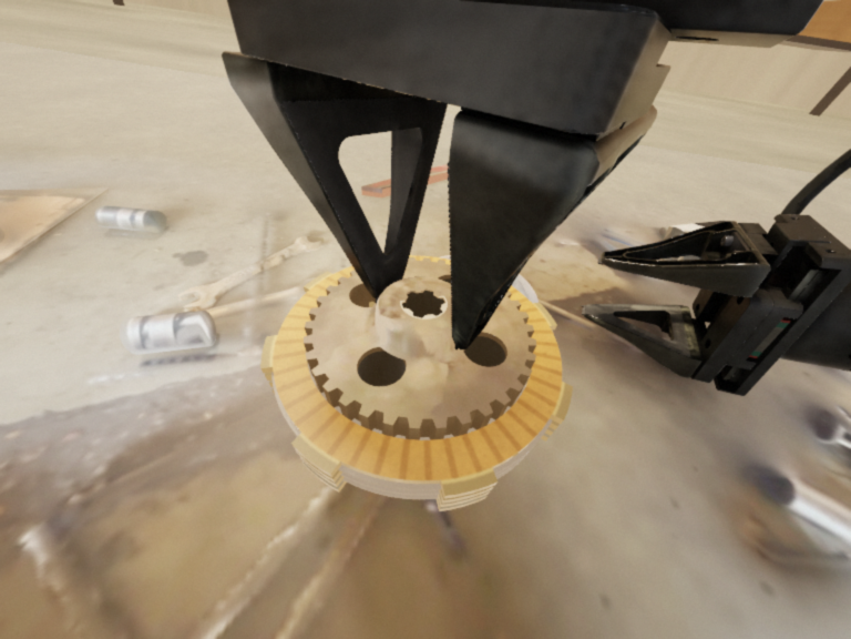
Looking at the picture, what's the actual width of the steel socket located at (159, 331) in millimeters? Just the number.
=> 24
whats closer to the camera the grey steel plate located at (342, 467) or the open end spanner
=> grey steel plate
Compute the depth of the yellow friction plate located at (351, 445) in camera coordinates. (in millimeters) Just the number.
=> 86
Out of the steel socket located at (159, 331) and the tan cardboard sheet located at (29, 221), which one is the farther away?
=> tan cardboard sheet
